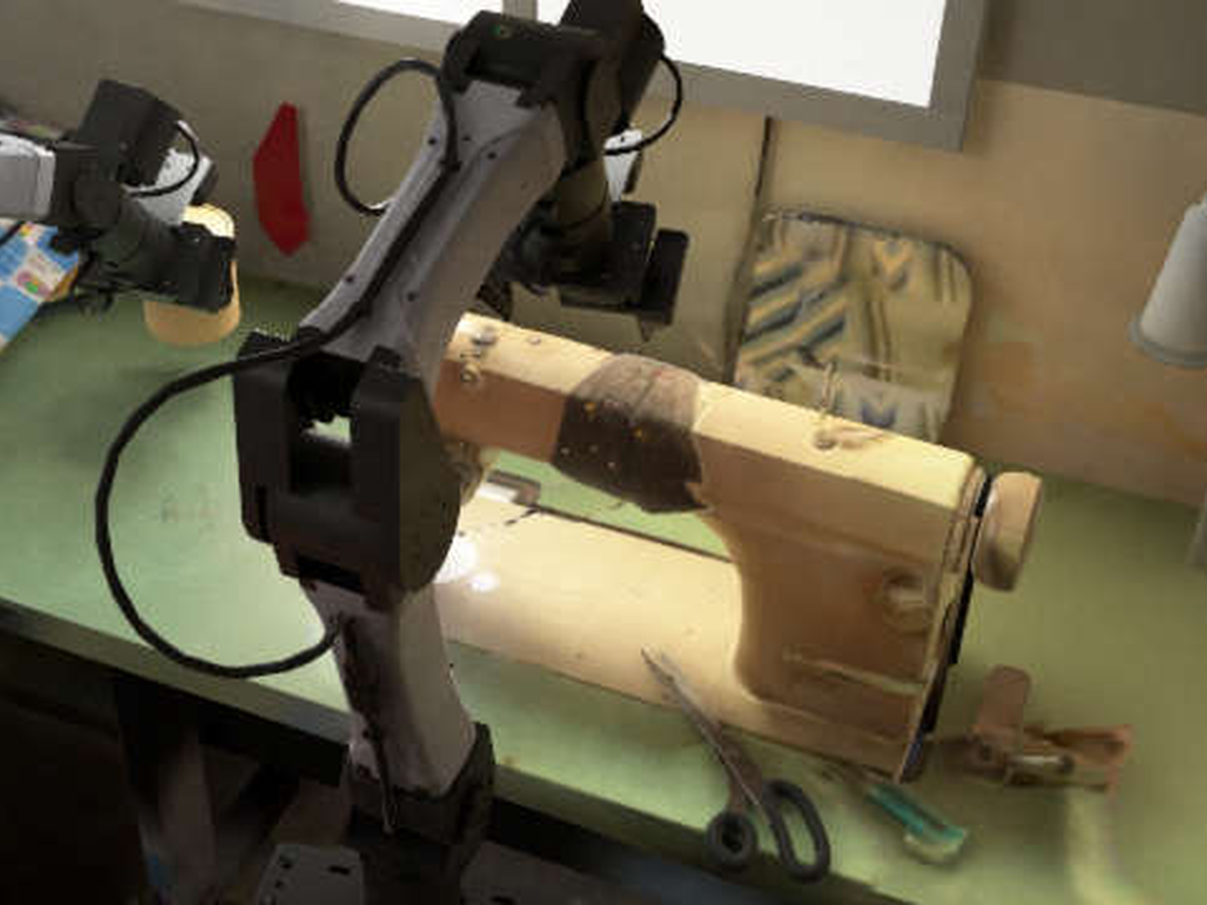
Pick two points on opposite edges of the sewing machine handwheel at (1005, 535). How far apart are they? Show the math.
True size ≈ 8.2 cm
Endpoints: (991, 590), (1022, 472)
Size in pixels = √((1022 - 991)² + (590 - 472)²) = 122 px
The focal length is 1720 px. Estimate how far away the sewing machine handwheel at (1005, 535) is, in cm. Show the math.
Distance from the camera = focal length × true size / size in pixels = 1720 × 8.2 / 122 = 115.6 cm
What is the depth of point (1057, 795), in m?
1.212
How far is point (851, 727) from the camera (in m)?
1.255
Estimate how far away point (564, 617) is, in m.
1.345
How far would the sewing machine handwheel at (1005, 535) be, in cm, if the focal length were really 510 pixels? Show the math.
Distance from the camera = focal length × true size / size in pixels = 510 × 8.2 / 122 = 34.3 cm
